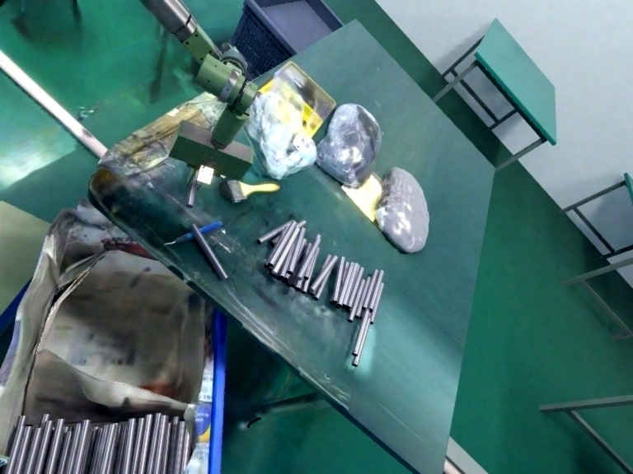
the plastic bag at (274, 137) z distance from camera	103.6 cm
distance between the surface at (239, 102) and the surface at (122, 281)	71.2 cm
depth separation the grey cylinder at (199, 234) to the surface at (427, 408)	18.6 cm
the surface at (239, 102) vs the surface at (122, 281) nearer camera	the surface at (239, 102)
